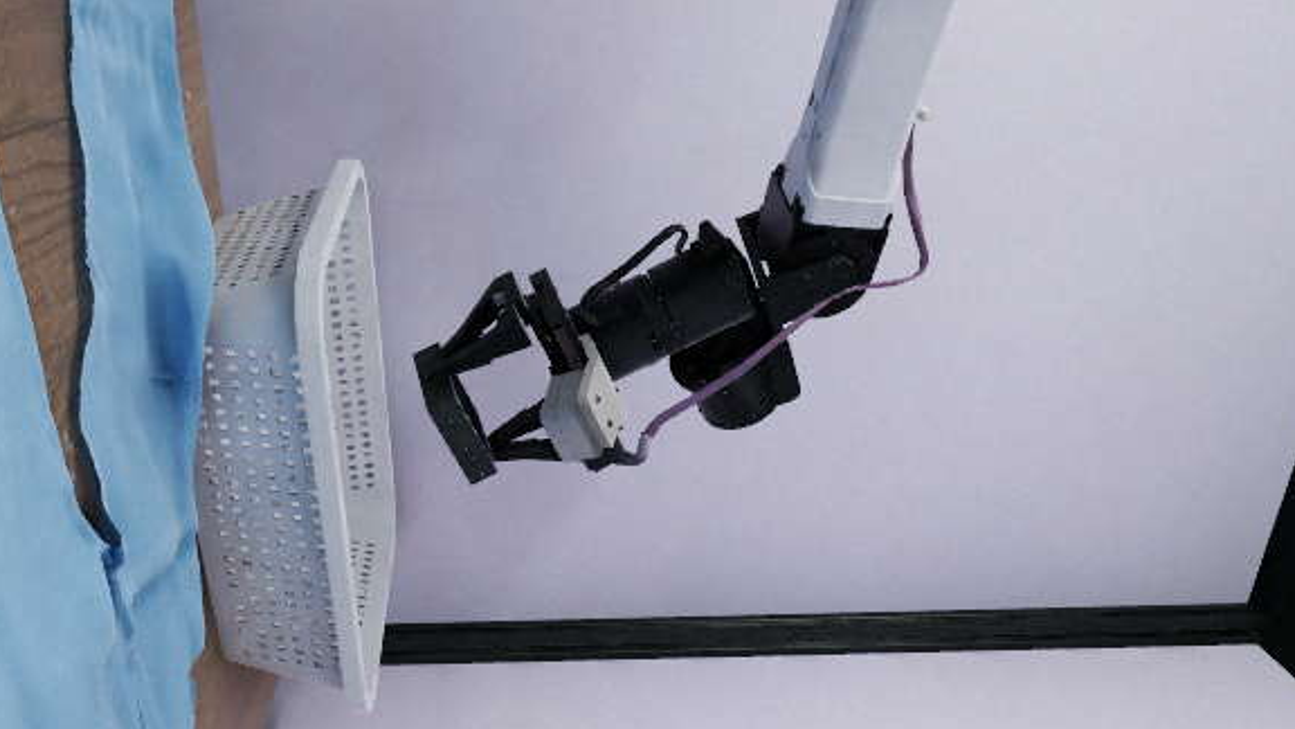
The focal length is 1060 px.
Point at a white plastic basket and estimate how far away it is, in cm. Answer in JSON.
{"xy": [297, 230], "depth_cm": 69.3}
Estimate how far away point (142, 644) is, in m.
0.597
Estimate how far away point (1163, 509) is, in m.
0.996
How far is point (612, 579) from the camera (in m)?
1.026
